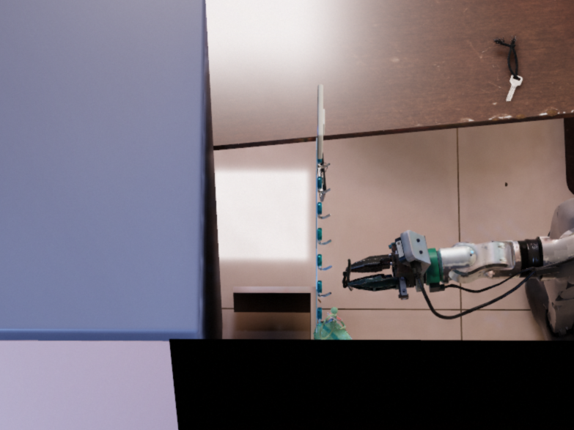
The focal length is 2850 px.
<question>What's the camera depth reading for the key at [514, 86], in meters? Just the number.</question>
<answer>4.88</answer>
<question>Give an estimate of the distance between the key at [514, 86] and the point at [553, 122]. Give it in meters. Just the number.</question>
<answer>0.81</answer>
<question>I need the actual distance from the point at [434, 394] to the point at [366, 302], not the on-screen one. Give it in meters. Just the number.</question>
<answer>2.92</answer>
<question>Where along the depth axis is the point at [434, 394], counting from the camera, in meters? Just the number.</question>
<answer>2.60</answer>
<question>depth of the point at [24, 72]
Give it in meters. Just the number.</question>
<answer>4.18</answer>
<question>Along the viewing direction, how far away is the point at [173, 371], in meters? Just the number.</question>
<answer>2.55</answer>
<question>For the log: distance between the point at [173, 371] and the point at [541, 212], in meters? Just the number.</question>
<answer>3.11</answer>
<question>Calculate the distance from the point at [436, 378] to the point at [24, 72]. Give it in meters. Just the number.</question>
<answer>1.74</answer>
